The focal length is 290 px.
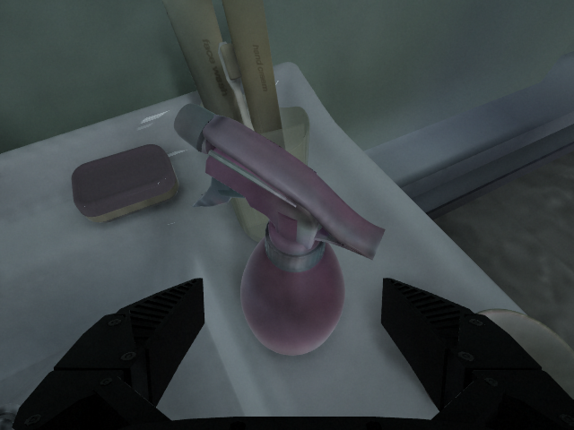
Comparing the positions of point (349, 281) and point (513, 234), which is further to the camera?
point (513, 234)

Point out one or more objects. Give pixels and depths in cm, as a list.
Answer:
- pink spray bottle [295, 301]: 16.5 cm
- mauve soap container [105, 193]: 29.8 cm
- rounded rectangular block [109, 215]: 30.5 cm
- toothbrush [229, 63]: 22.7 cm

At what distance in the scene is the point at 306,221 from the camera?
0.117 m

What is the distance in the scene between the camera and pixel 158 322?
4.63 inches

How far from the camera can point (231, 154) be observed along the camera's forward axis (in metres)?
0.109

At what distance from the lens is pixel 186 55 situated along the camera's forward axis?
262mm

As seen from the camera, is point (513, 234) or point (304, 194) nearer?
point (304, 194)

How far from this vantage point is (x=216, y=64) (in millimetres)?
272

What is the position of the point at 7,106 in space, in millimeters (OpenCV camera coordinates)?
(-351, -137, 365)

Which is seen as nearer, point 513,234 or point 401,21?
point 401,21

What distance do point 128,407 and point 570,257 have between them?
1587 millimetres

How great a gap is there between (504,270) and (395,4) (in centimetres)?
106.3

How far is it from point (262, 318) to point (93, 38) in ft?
1.293

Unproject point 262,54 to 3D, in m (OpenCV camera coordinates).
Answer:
(-0.026, -0.172, 0.311)

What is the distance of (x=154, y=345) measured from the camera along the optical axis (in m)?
0.104

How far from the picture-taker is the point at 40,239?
0.310 metres

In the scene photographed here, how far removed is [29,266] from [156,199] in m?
0.142

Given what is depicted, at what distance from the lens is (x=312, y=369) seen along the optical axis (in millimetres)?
243
